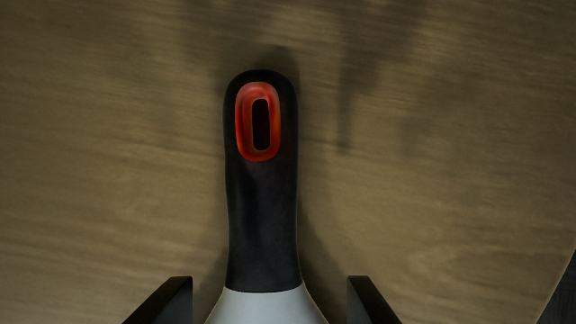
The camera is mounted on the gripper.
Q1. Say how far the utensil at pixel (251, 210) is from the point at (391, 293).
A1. 97 millimetres

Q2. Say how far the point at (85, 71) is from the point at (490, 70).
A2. 224 millimetres

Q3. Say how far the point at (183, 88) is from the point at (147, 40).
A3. 33 millimetres

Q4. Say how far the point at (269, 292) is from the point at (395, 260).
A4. 76 millimetres

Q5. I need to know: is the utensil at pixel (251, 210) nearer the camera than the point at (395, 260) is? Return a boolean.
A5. True

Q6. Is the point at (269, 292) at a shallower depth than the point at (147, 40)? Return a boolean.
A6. True

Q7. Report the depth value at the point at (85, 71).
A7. 137 millimetres

